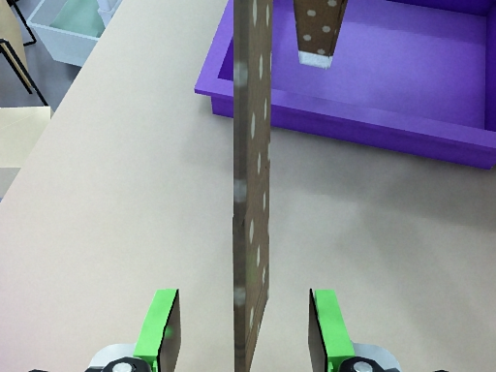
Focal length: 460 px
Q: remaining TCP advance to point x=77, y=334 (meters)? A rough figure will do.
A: Around 0.26 meters.
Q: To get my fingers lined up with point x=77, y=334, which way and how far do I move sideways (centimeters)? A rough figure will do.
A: Left 17 centimeters.
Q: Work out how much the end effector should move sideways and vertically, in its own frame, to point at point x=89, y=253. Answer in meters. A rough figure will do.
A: Left 0.17 meters and down 0.13 meters.
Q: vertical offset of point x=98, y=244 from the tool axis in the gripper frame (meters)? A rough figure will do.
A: Down 0.12 meters.
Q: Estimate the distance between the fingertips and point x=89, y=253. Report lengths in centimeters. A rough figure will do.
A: Around 39 centimeters.
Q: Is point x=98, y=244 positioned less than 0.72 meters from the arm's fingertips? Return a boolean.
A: True
